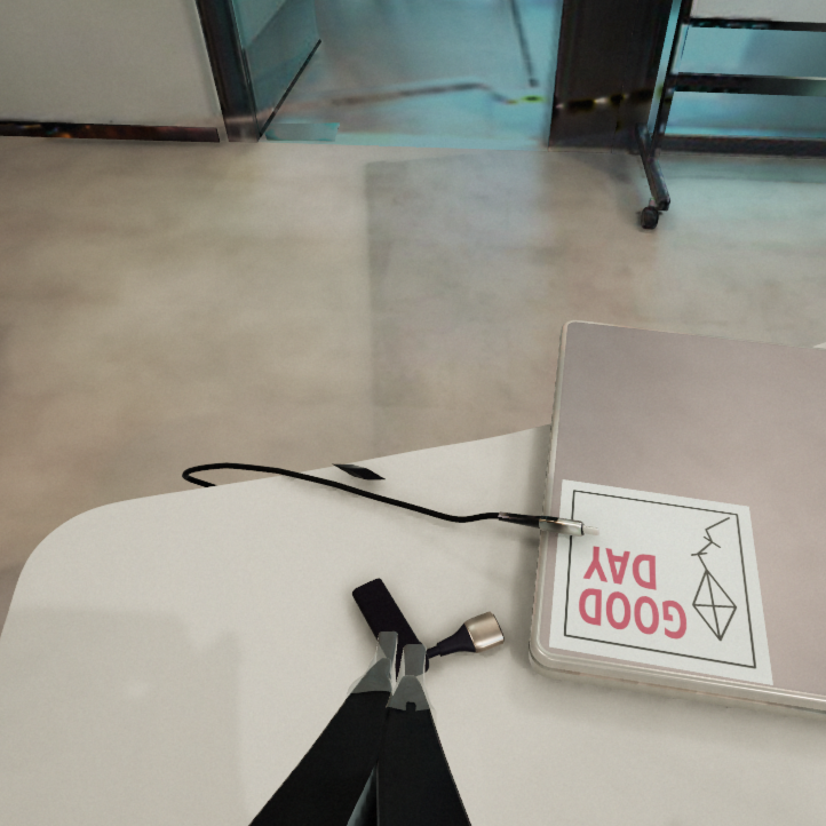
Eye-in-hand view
Q: how far forward must the claw go to be level with the charging cable at column 569, row 526
A: ~17.6 centimetres
Q: How far away from the fingertips is the spot at column 484, row 746?
A: ~18.6 centimetres
Q: What left-right shift would put the TCP in line with the charging cable at column 569, row 526?
A: right 5.3 centimetres
Q: Does the end effector need a leftward or rightward shift to align with the spot at column 746, row 590?
A: right
Q: What's the z-distance of the spot at column 746, row 590 from the camera?
A: ~29.5 centimetres
